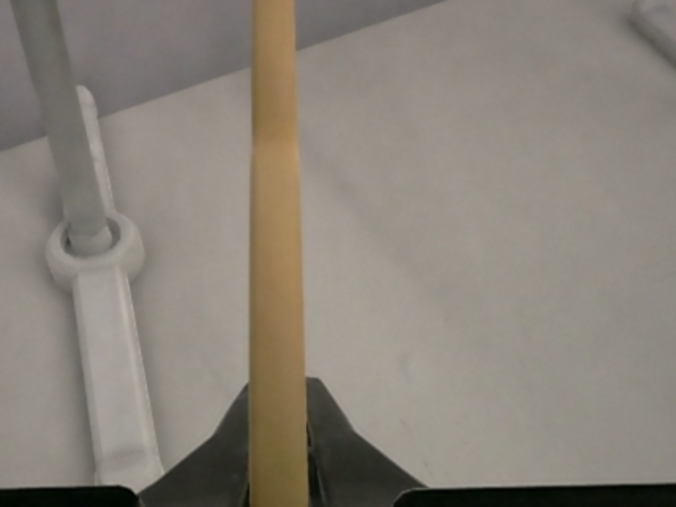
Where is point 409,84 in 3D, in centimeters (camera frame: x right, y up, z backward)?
(6.1, 14.4, -62.7)

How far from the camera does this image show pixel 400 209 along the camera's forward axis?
0.518 metres

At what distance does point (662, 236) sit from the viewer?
503mm

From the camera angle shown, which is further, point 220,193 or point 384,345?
point 220,193

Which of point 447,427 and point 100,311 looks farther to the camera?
point 100,311

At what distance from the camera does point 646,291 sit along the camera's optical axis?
0.468 metres

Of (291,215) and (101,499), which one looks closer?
(101,499)

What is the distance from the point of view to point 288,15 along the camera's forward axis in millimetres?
85

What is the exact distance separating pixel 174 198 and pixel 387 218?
156 millimetres

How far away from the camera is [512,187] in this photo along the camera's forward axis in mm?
536

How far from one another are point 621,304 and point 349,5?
0.398 m

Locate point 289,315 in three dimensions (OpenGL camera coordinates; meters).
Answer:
(-0.004, -0.006, -0.065)

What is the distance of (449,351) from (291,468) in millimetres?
379

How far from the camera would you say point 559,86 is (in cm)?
62.7

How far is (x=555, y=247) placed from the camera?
494 mm

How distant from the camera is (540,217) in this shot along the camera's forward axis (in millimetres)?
514

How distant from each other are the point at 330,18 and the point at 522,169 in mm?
263
